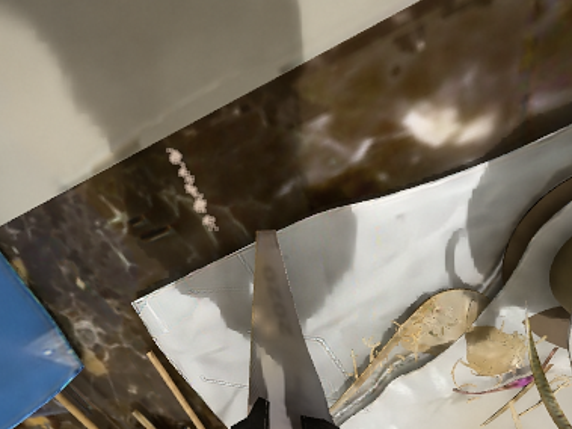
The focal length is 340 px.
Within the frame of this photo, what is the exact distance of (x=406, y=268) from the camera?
0.138 meters

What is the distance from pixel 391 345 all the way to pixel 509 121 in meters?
0.097

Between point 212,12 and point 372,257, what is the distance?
0.110m

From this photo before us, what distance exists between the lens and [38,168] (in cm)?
15.6

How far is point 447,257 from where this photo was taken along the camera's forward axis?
5.28 inches

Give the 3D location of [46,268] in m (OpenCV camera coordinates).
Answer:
(-0.127, 0.029, 0.175)

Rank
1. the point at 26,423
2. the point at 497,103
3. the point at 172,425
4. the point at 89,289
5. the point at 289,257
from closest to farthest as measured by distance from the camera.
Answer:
the point at 497,103, the point at 289,257, the point at 89,289, the point at 172,425, the point at 26,423

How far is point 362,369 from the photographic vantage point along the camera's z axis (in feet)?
0.513

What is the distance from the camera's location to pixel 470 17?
11.2 cm

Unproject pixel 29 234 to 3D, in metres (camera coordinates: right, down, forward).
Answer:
(-0.131, 0.011, 0.169)

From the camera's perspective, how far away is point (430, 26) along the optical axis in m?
0.114

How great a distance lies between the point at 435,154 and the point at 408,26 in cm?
4.4

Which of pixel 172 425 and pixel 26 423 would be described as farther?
pixel 26 423

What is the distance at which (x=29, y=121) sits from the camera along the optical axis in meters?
0.149

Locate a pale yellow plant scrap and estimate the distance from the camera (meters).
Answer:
(494, 345), 0.135 meters

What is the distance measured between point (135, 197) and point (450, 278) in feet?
0.458

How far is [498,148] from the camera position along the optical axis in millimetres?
122

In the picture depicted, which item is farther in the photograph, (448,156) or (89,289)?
(89,289)
